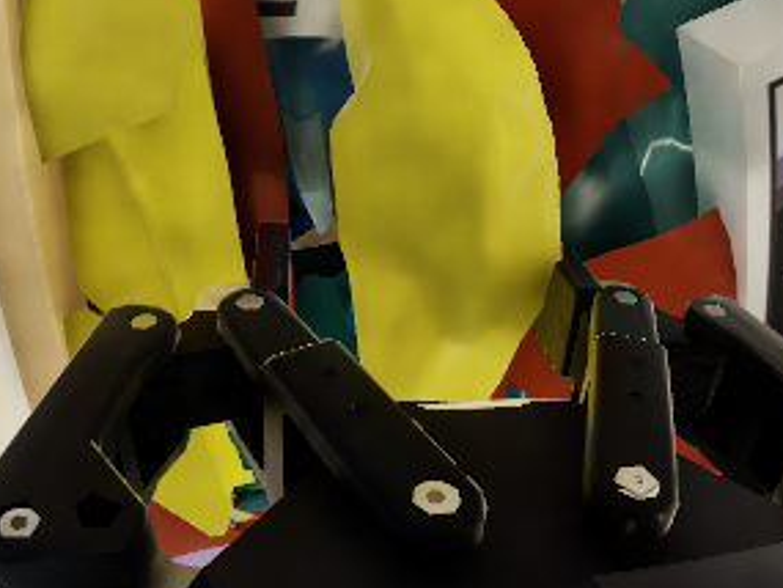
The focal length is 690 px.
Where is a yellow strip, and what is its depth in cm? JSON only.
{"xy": [421, 75], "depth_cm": 13.1}
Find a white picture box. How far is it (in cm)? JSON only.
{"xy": [778, 70], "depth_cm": 15.0}
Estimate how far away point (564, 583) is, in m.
0.070
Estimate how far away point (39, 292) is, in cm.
16.9
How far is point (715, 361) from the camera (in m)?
0.120
